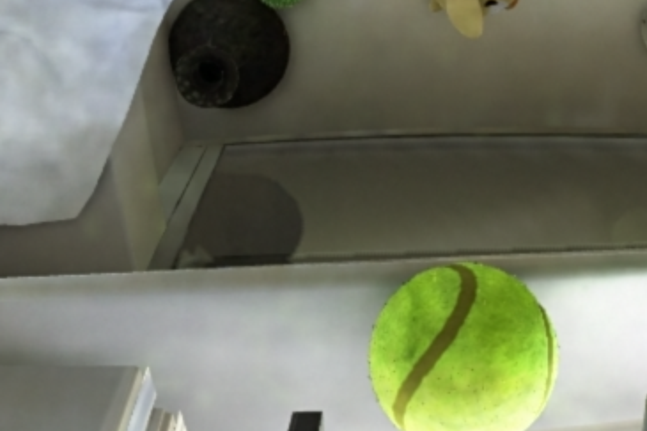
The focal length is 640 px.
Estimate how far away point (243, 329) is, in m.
0.243
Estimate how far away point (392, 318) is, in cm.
19.5
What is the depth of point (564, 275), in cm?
23.3
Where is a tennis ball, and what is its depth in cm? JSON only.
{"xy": [452, 376], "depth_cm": 17.9}
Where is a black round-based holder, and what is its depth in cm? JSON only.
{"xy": [226, 61], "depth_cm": 37.7}
